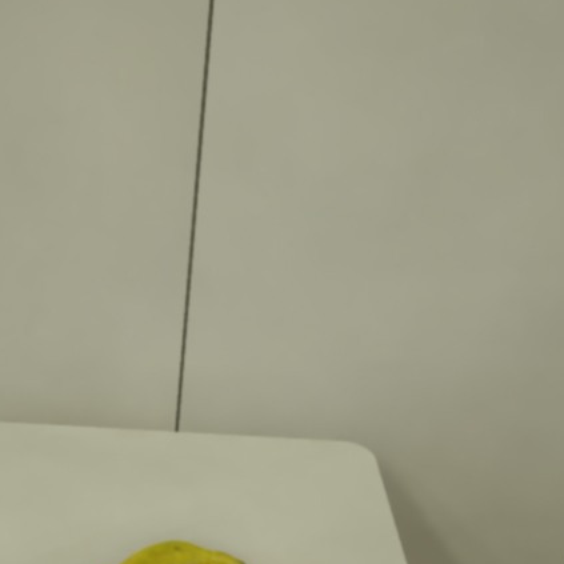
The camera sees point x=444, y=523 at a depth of 37in.
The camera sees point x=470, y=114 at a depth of 31in.
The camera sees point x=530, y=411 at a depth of 35in.
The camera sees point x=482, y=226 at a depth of 32in.
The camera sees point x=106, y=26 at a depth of 28in.
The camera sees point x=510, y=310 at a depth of 34in.
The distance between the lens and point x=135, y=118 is 29in.
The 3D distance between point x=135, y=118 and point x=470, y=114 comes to 10in.
